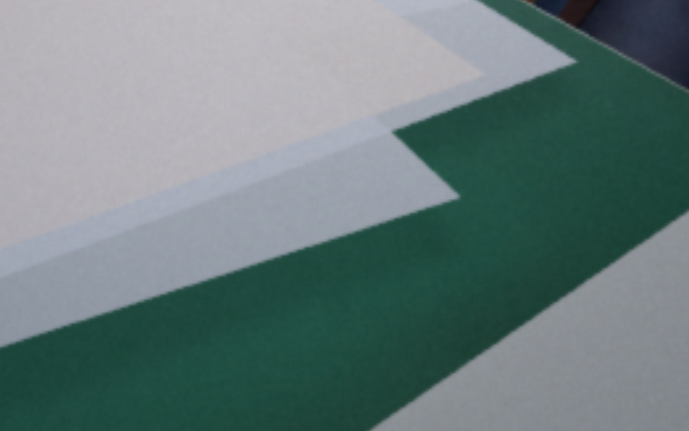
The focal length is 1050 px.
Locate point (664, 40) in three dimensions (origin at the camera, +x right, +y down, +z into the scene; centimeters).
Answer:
(33.8, -18.8, 114.9)

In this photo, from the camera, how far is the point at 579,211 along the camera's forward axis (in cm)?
15.0

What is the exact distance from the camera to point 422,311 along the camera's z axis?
0.429ft

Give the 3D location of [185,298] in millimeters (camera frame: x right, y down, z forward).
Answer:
(-19, 10, 127)

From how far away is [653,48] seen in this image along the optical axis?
115.5 cm

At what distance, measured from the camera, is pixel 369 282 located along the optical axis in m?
0.13

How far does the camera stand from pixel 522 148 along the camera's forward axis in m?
0.16

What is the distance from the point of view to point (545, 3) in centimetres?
157.0

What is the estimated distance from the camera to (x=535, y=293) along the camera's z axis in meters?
0.14

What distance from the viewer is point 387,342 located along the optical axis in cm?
12.6

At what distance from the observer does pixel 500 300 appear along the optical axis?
5.27 inches

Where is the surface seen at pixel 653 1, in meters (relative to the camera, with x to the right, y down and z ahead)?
(0.333, -0.234, 1.165)
